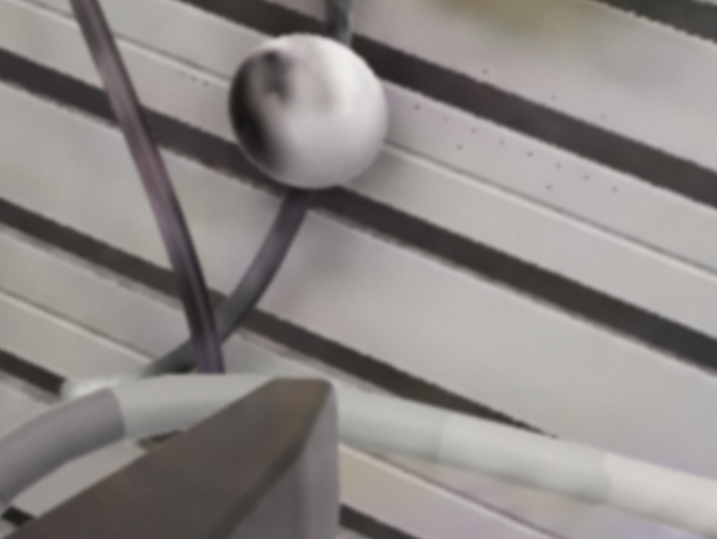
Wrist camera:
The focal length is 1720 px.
Find the depth of the glossy grey knob at x=283, y=88.
(A) 9.8 cm
(B) 32.0 cm
(C) 21.6 cm
(D) 14.5 cm
Answer: B
Give me the range from the camera to point x=97, y=257.
(A) 69.3 cm
(B) 235.6 cm
(C) 127.8 cm
(D) 37.6 cm
Answer: D
How far is point x=626, y=276 from where the picture was taken?
(A) 168.4 cm
(B) 57.1 cm
(C) 98.0 cm
(D) 33.2 cm
Answer: D
Given point x=551, y=420 and point x=262, y=518, return the one farther from the camera.
(A) point x=551, y=420
(B) point x=262, y=518
Answer: A
Is it the case that point x=179, y=257 lies farther from the camera than point x=405, y=410?
(A) No
(B) Yes
Answer: B
At what distance from the camera does point x=497, y=147 appear?
(A) 22.9 cm
(B) 33.9 cm
Answer: B
